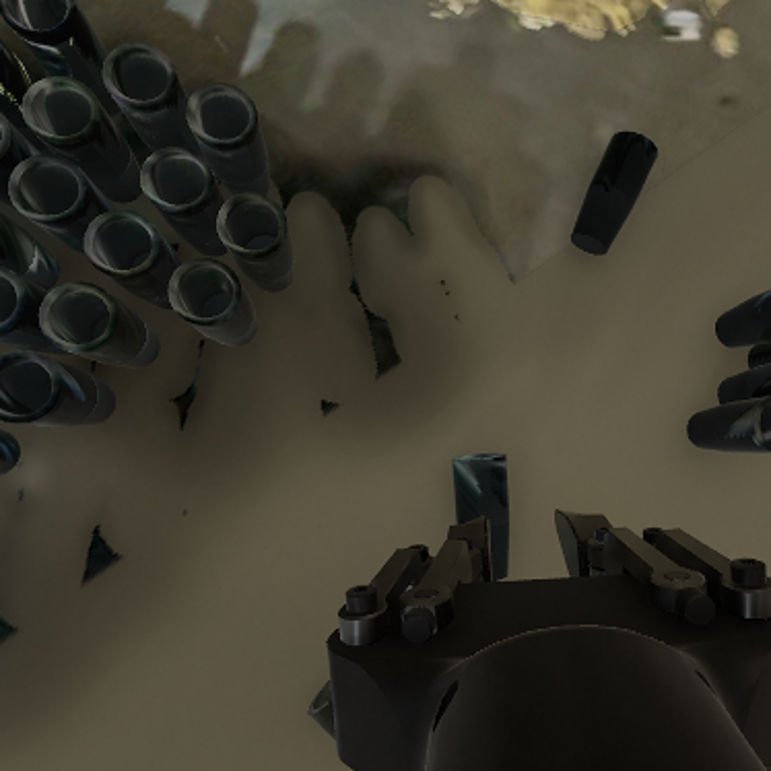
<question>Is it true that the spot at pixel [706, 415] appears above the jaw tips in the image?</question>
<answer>Yes.</answer>
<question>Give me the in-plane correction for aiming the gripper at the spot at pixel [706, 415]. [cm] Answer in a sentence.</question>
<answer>To center the spot at pixel [706, 415] on the tool axis, the gripper moves 8.8 cm to the right and 3.7 cm up.</answer>
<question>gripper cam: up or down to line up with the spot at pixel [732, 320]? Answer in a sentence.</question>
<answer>In this camera frame, the fingers aim at the spot at pixel [732, 320] once they move up.</answer>
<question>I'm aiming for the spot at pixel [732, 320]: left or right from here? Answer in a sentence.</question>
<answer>The spot at pixel [732, 320] lies to the gripper's right.</answer>
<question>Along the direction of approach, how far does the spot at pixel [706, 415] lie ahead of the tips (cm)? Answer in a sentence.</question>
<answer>For the fingertips to be even with the spot at pixel [706, 415], the arm must advance 4.7 cm.</answer>
